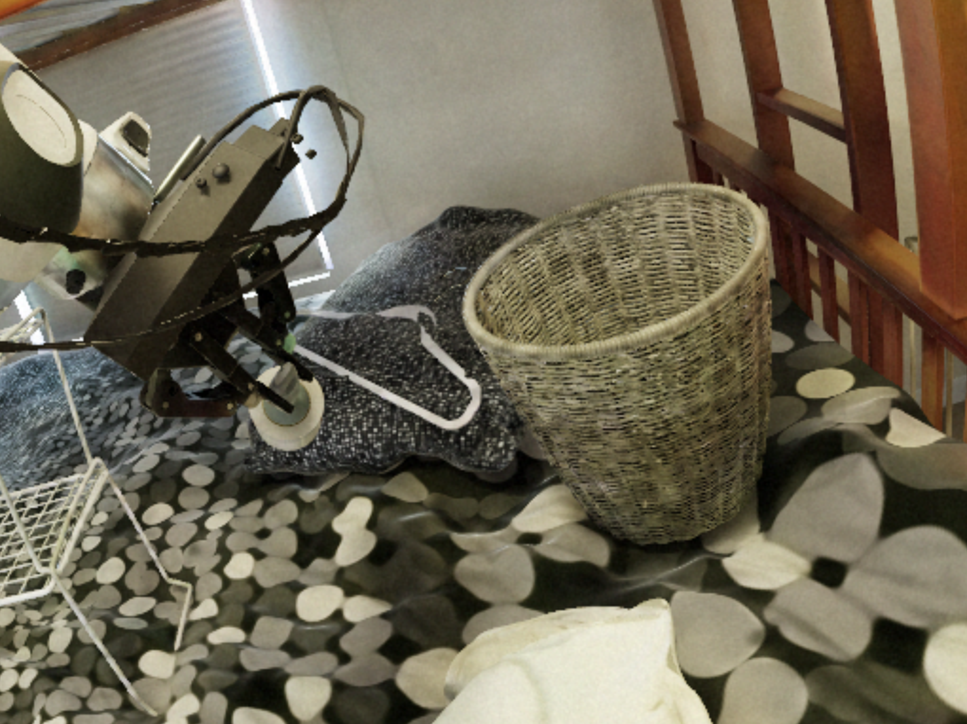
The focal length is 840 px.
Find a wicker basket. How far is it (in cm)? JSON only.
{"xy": [554, 391], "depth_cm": 65.9}
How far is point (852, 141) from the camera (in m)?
0.96
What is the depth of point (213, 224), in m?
0.41
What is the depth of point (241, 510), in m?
1.05
